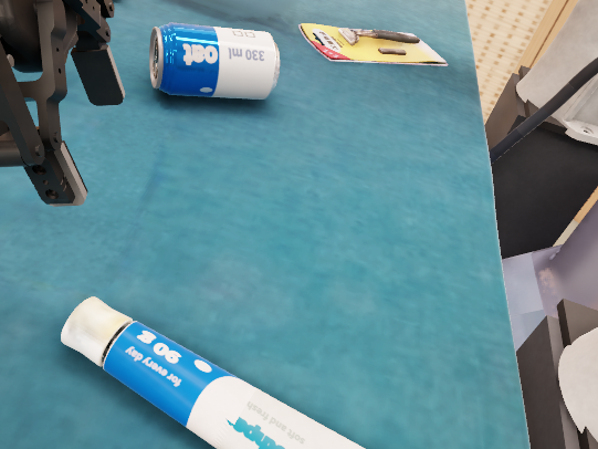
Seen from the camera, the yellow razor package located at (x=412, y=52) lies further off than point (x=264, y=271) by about 15 inches.
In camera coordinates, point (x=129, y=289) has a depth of 14 inches.
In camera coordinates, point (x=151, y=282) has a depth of 14 inches.
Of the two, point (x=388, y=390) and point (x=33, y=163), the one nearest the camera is point (x=33, y=163).
